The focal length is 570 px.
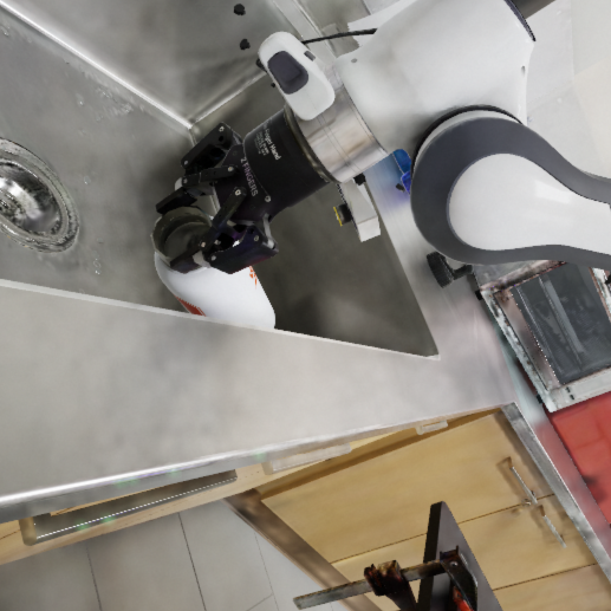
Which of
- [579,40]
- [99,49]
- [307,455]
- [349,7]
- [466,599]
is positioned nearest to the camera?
[307,455]

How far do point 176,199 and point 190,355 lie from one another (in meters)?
0.325

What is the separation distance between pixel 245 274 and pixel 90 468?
0.439m

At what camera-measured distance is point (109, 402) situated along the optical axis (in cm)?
21.3

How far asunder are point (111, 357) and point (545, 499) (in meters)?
1.563

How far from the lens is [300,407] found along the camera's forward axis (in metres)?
0.348

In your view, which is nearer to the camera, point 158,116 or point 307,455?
point 307,455

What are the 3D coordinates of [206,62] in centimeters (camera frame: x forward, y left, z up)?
(90.1, 15.3, 37.6)

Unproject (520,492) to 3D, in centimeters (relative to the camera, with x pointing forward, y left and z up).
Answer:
(150.7, -57.4, -49.9)

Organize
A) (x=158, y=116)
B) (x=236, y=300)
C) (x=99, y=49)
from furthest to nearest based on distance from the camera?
(x=158, y=116) > (x=99, y=49) > (x=236, y=300)

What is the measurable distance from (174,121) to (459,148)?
70.2 cm

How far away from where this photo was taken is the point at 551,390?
1690mm

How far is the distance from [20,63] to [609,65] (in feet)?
4.845

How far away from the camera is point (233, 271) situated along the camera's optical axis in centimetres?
52.9

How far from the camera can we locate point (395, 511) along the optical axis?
158.4cm

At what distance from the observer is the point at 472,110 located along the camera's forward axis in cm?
44.1

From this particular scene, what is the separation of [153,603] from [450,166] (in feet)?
4.051

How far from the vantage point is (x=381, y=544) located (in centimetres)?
168.1

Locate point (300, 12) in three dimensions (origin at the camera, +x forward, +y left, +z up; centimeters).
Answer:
(101.6, 0.8, 51.0)

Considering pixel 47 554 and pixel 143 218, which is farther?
pixel 47 554

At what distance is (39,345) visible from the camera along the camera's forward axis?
19.7 cm

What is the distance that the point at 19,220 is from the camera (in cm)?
64.3

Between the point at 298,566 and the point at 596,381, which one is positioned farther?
the point at 298,566
